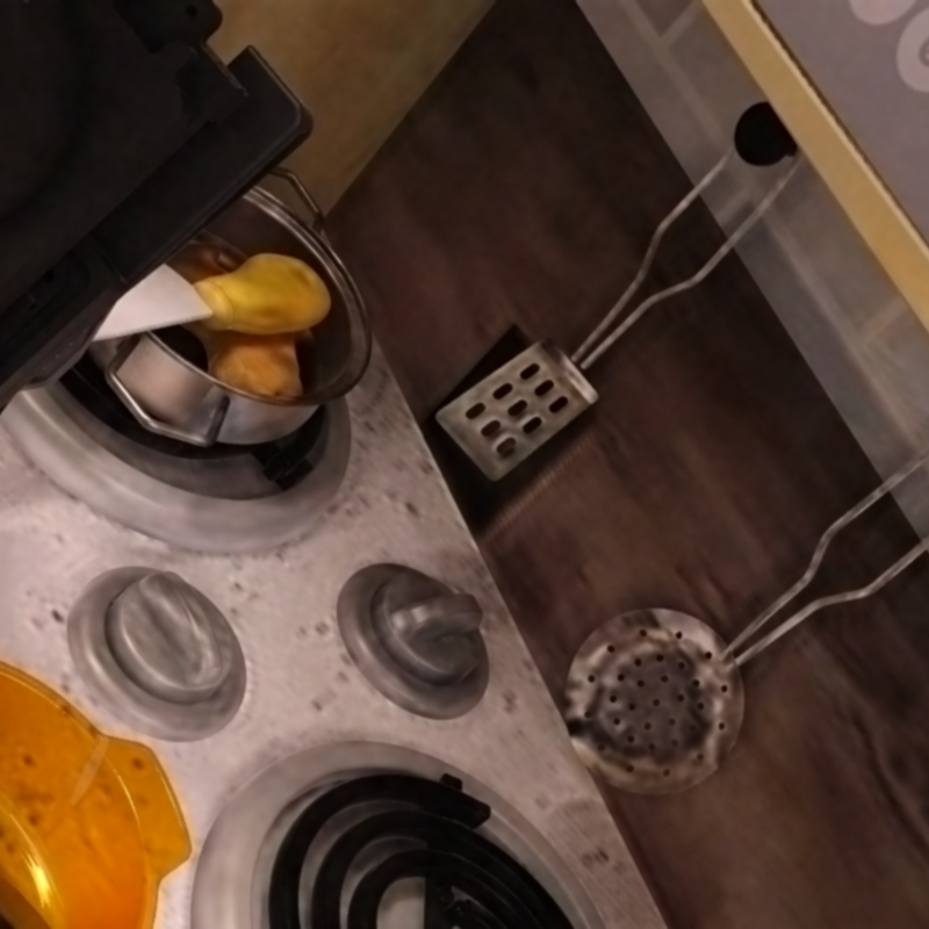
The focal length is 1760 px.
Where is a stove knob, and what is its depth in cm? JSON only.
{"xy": [170, 629], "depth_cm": 46.9}
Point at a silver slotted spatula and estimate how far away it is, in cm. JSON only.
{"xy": [501, 465], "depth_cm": 54.5}
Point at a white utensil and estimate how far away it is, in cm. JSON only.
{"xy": [164, 295], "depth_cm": 49.6}
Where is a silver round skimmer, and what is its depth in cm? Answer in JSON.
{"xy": [612, 632], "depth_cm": 51.4}
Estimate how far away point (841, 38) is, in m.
0.306
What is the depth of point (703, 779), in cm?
48.9
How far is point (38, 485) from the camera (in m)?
0.499
